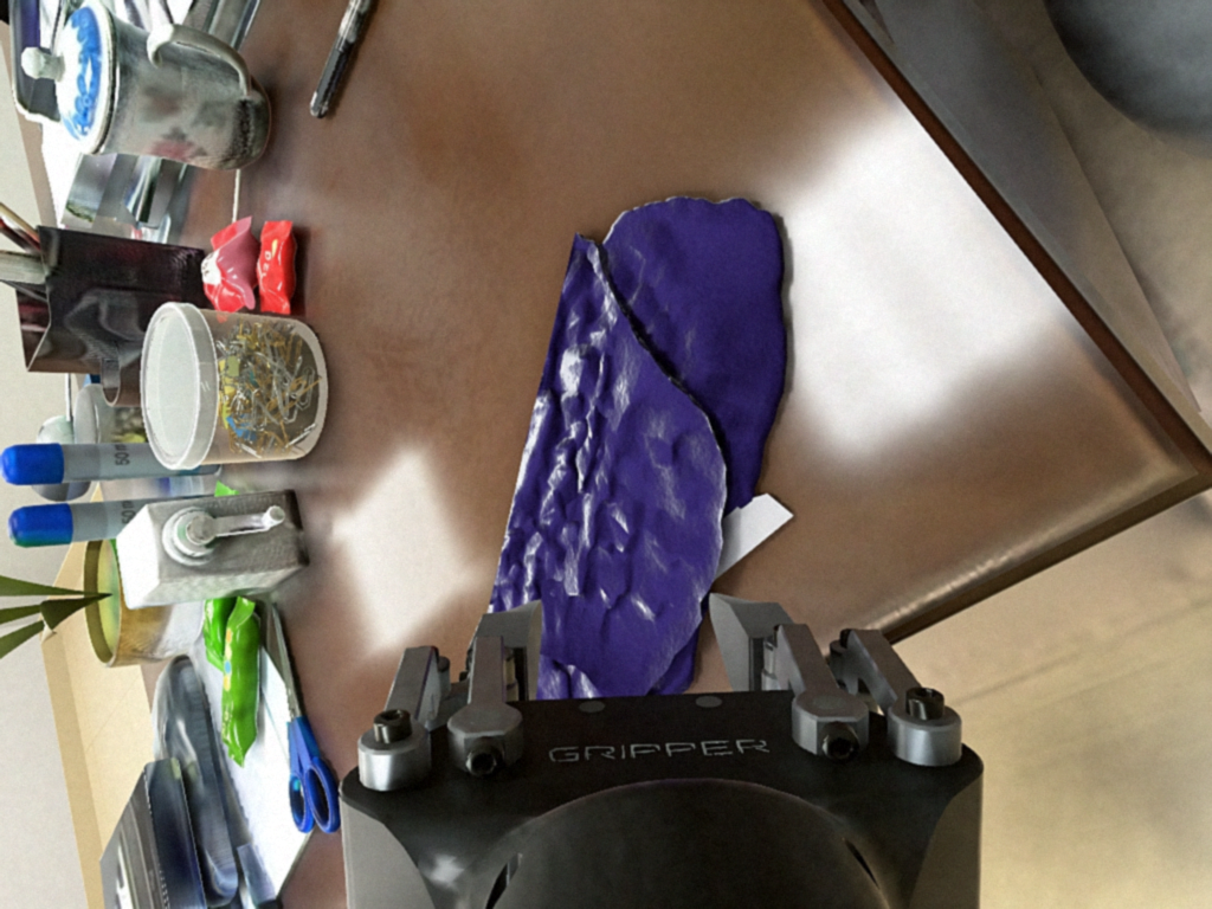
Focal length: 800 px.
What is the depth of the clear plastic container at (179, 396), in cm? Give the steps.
Physical size ≈ 9.5 cm
Opposite edges: (179, 303), (179, 469)
Apparent size = 469 - 303 = 166 px
Distance from the camera = focal length × physical size / apparent size = 800 × 9.5 / 166 = 45.8 cm
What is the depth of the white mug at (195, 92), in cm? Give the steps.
Physical size ≈ 9.5 cm
Opposite edges: (116, 84), (268, 101)
Apparent size = √((268 - 116)² + (101 - 84)²) = 153 px
Distance from the camera = focal length × physical size / apparent size = 800 × 9.5 / 153 = 49.7 cm
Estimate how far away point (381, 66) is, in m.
0.442
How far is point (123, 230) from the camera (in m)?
0.754
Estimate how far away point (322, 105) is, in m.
0.475
